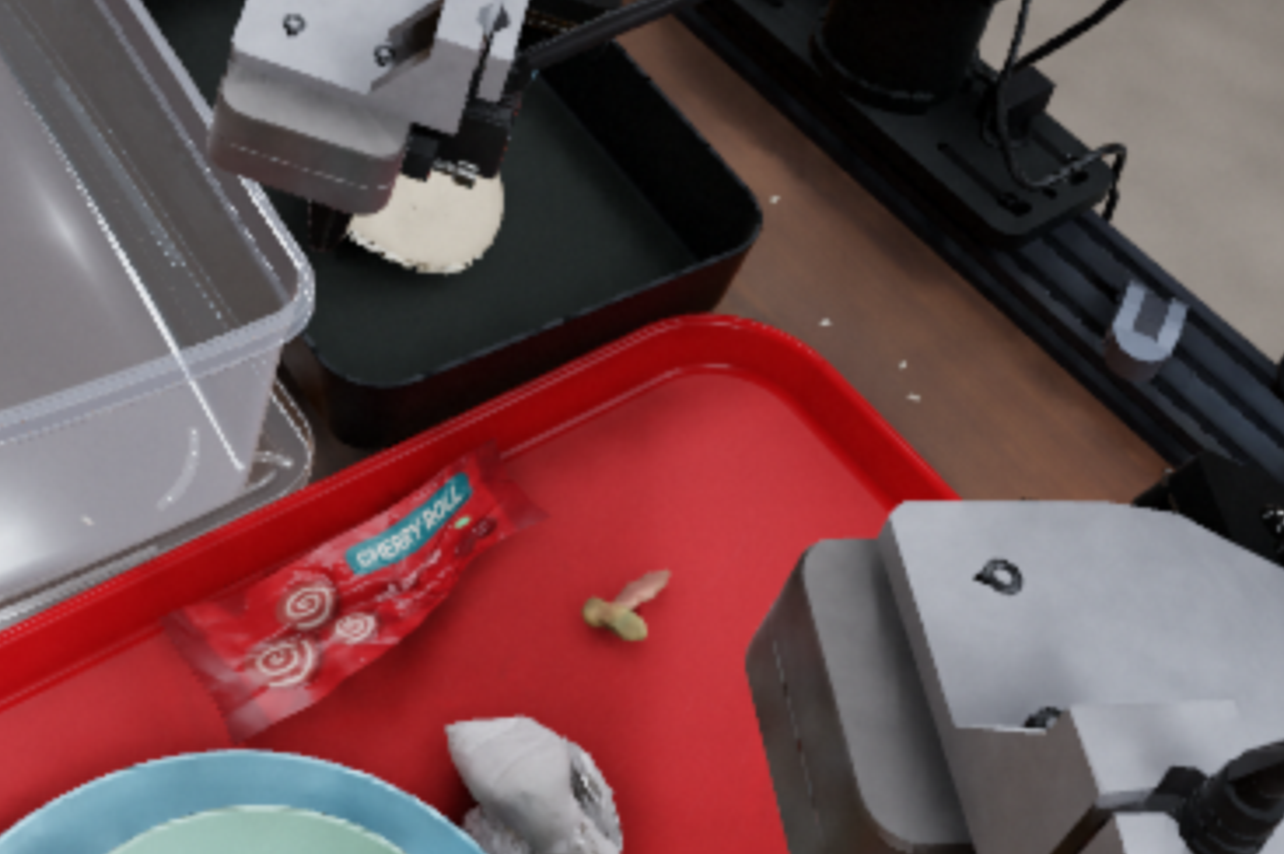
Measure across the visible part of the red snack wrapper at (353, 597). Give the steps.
True size ≈ 12.8 cm
Opposite edges: (198, 682), (531, 501)
Size in the image = √((531 - 198)² + (682 - 501)²) = 379 px
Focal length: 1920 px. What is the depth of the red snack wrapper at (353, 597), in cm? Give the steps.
Depth = focal length × true size / size in the image = 1920 × 12.8 / 379 = 64.8 cm
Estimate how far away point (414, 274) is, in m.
0.720
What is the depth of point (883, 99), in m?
0.771
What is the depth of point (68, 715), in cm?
57.8
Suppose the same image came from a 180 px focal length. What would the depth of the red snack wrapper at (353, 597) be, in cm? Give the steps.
Depth = focal length × true size / size in the image = 180 × 12.8 / 379 = 6.1 cm
